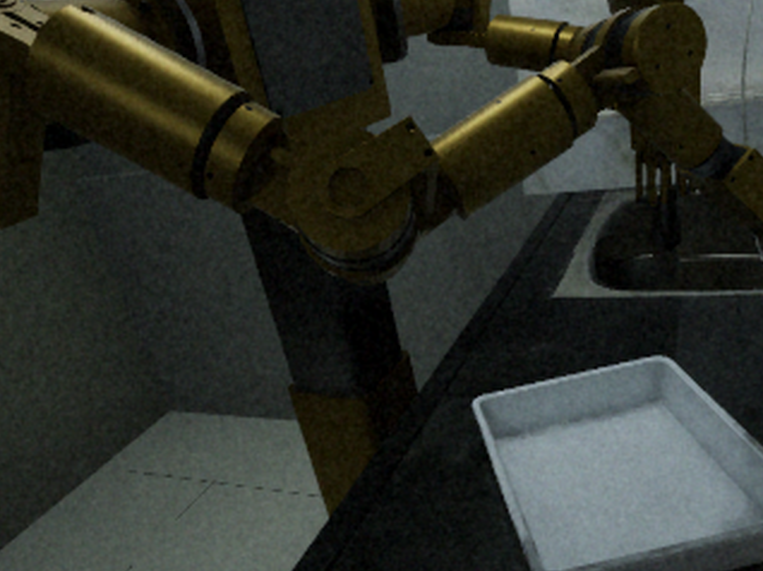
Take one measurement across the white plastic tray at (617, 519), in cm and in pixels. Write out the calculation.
Real size ≈ 24.3 cm
Edges: (506, 506), (761, 446)
Size in pixels = √((761 − 506)² + (506 − 446)²) = 262 px
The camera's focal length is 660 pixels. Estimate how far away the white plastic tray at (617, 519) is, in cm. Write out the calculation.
Depth = focal length × real size ÷ size in pixels = 660 × 24.3 ÷ 262 = 61.2 cm
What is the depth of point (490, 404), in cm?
77.0
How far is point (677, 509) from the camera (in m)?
0.628
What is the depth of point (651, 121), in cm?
58.3
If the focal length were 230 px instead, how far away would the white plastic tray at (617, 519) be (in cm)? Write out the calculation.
Depth = focal length × real size ÷ size in pixels = 230 × 24.3 ÷ 262 = 21.3 cm
